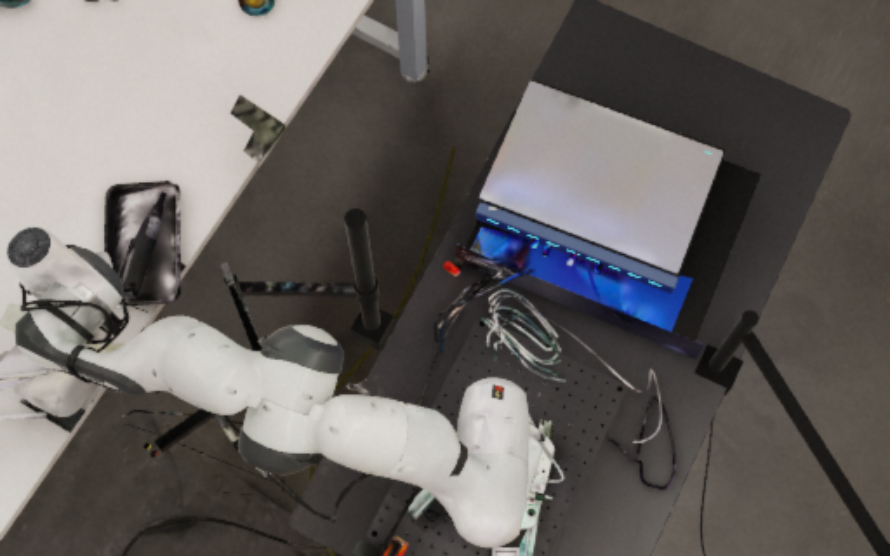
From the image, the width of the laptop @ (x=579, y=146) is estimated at 0.39 meters.
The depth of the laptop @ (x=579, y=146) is 2.41 meters.
